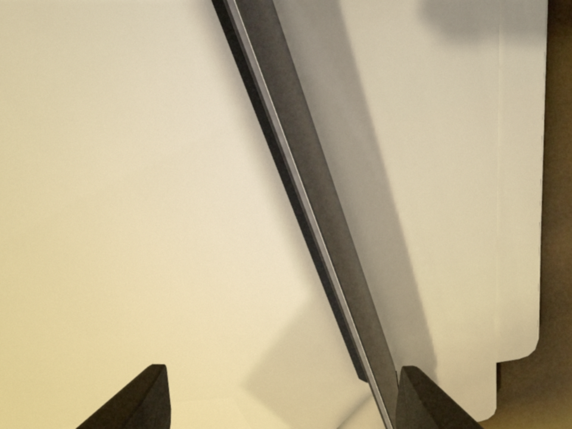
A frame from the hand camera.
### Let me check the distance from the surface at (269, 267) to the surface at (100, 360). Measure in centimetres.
about 14.7 cm

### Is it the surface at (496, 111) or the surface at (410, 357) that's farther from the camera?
the surface at (410, 357)

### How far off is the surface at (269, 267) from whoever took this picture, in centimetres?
about 35.2 cm

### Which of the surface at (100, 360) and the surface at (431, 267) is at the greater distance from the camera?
the surface at (100, 360)

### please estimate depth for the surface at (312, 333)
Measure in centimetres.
about 38.1 cm

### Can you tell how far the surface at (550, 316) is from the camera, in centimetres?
about 38.7 cm

